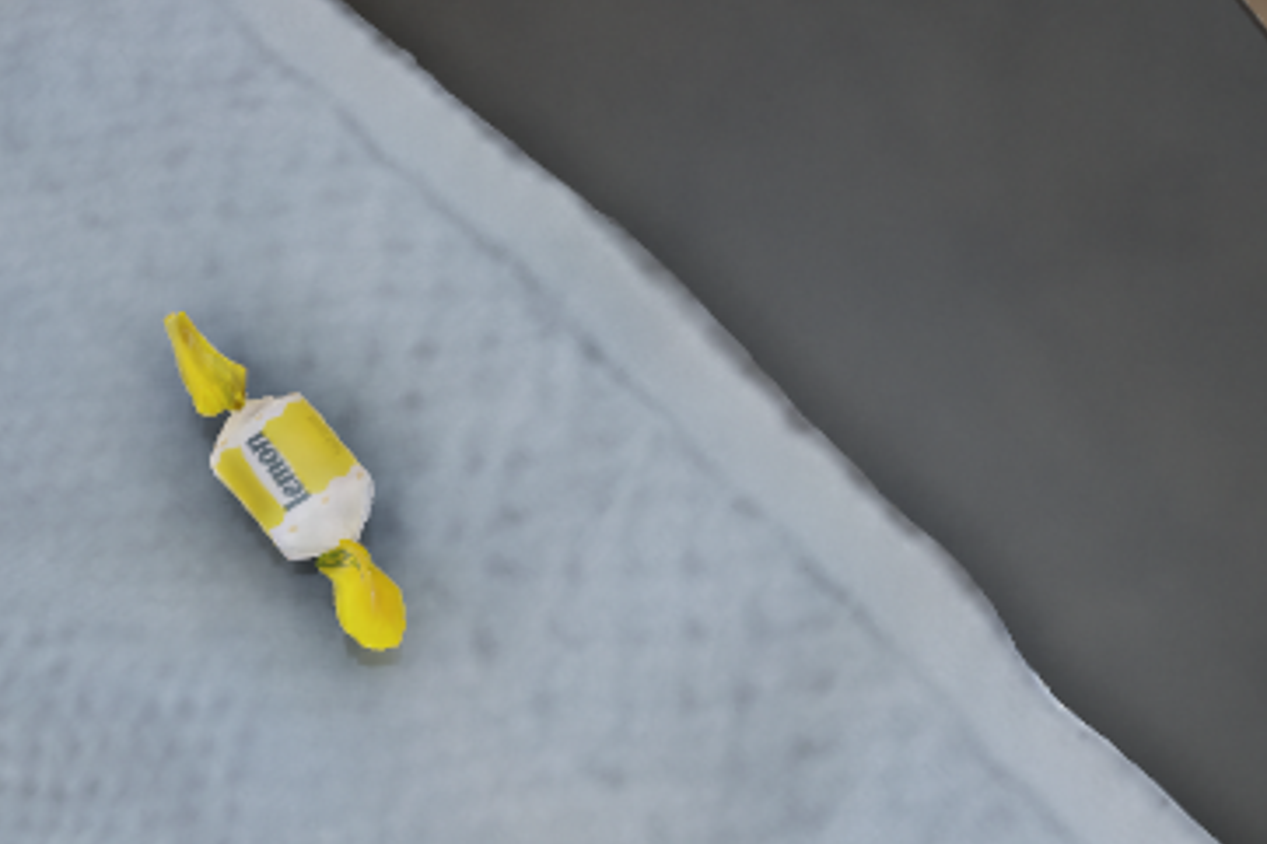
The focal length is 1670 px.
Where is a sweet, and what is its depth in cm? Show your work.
Position in the image: (292, 439)
Endpoints: (164, 319), (405, 611)
Size in pixels = √((405 − 164)² + (611 − 319)²) = 379 px
Actual size ≈ 5.2 cm
Depth = focal length × actual size ÷ size in pixels = 1670 × 5.2 ÷ 379 = 22.9 cm
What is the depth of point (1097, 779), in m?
0.21
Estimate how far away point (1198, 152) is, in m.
0.26
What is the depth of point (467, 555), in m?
0.23
